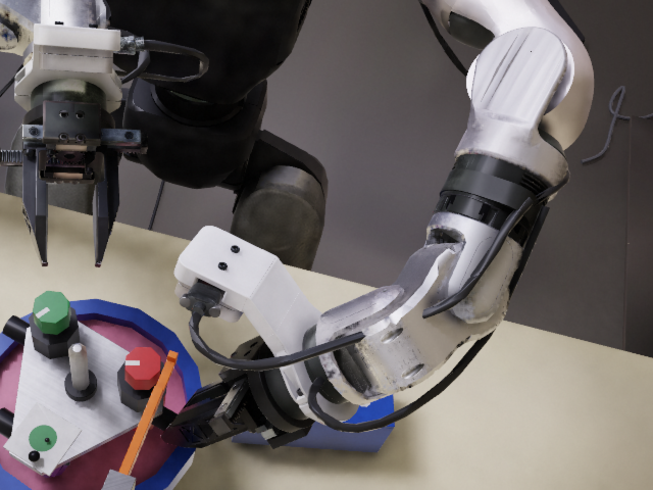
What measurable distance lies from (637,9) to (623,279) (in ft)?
2.44

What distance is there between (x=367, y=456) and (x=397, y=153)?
1231 mm

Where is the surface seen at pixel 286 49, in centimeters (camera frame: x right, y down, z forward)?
(-3.4, -16.5, 87.3)

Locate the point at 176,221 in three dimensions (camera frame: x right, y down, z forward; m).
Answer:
(-0.263, -0.042, 1.807)

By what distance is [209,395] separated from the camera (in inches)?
26.60

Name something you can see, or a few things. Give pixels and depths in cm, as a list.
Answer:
- triangular plate assembly (83, 385): 64.0 cm

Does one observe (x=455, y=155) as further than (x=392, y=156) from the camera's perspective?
No

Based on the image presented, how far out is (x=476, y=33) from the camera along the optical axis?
67.4 cm

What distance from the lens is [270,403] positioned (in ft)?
2.02

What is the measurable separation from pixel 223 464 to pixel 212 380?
0.07 meters

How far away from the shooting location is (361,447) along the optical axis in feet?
2.64

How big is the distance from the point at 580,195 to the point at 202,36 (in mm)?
1332

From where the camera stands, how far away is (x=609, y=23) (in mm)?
2314

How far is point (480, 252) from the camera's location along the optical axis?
593 mm

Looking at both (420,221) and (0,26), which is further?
(420,221)

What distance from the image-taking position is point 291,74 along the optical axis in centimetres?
204.4

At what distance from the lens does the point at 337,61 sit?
2086mm

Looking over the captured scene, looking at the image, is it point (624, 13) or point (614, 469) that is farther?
point (624, 13)
